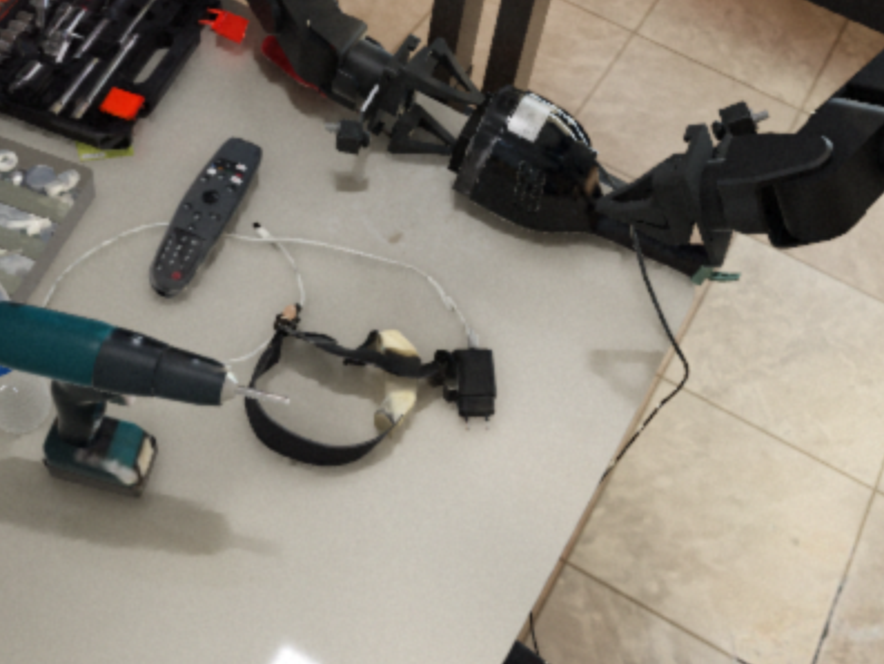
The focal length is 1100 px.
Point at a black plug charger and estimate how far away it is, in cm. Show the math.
Location: (482, 386)
Opposite edges: (471, 349), (477, 416)
Size in pixels = sqrt((477 - 471)**2 + (416 - 349)**2) = 67 px
Physical size ~ 6.7 cm
Distance = focal length * physical size / size in pixels = 1100 * 6.7 / 67 = 110.0 cm
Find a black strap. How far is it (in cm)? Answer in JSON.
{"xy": [399, 377], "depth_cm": 101.5}
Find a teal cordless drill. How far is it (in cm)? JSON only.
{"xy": [79, 368], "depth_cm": 78.8}
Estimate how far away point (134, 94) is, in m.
1.17
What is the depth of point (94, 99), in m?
1.17
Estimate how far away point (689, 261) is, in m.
1.16
